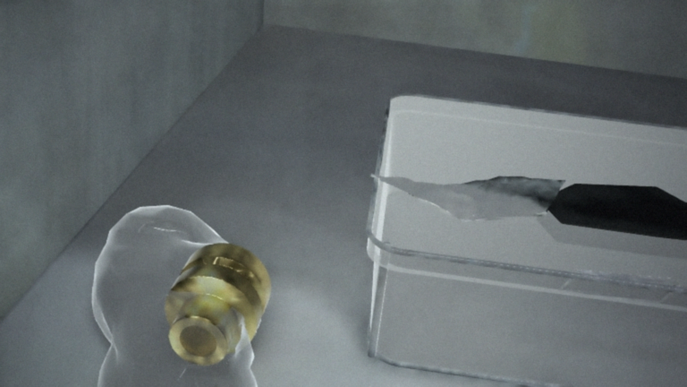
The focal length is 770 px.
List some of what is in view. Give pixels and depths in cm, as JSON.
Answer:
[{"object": "bagged brass fitting", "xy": [182, 292], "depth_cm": 20.3}]

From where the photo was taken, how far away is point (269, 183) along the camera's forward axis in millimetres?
307

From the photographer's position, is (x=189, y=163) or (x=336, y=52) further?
(x=336, y=52)

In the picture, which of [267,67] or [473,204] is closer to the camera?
[473,204]

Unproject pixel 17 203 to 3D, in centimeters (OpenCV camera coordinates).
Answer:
(-9.4, 0.3, 22.1)

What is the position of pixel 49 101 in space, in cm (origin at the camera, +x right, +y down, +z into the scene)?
(-8.8, -2.8, 23.1)

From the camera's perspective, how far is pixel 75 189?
25.8 centimetres

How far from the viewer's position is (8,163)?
213mm

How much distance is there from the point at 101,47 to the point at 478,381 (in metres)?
0.165

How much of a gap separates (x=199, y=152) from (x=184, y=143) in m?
0.011

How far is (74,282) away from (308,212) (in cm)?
8.9

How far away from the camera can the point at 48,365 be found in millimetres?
204

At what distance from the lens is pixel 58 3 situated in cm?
22.8

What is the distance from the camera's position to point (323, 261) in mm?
261

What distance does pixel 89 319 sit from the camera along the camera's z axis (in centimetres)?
22.2

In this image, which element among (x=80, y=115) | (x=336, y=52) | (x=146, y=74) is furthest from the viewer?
(x=336, y=52)

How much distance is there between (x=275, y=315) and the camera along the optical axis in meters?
0.232
